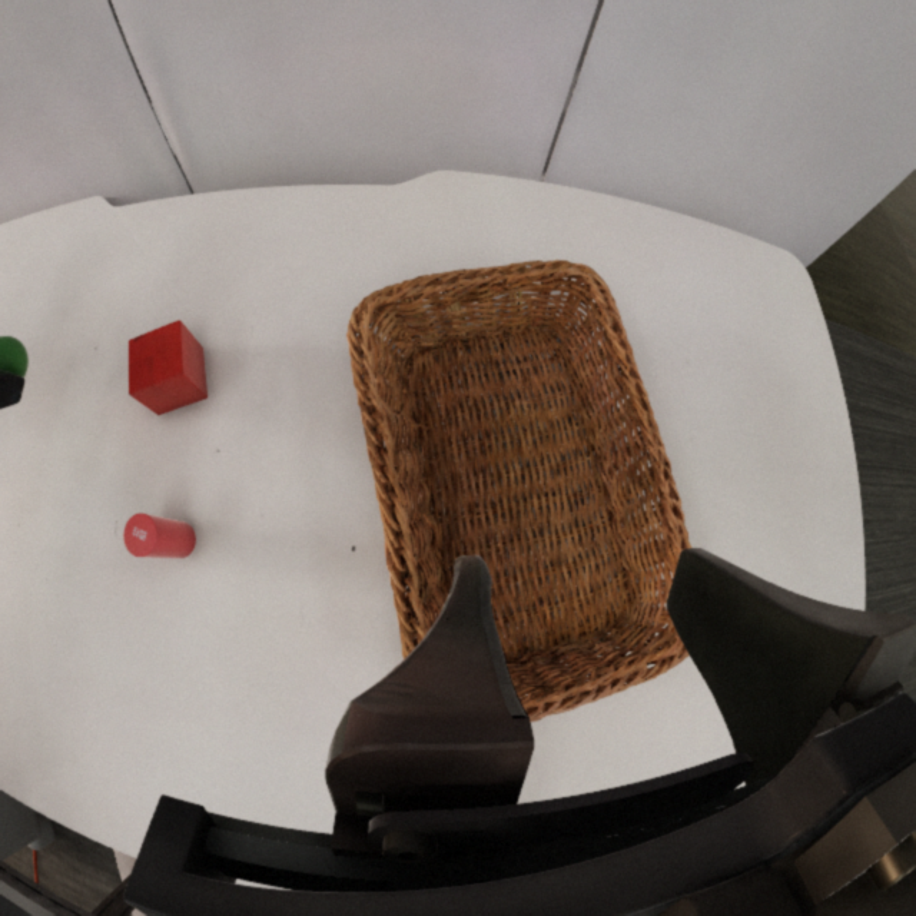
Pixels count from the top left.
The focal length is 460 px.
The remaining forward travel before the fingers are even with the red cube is 8.1 in.
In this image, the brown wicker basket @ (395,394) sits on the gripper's left.
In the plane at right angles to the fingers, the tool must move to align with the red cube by 9.4 in left and 2.2 in up.
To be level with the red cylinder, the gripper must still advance 5.1 in.
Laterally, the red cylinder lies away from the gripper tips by 8.7 in left.
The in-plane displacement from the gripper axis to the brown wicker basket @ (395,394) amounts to 2.6 in left and 0.5 in up.
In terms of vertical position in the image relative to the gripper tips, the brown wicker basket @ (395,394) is further up.
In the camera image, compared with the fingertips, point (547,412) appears higher.
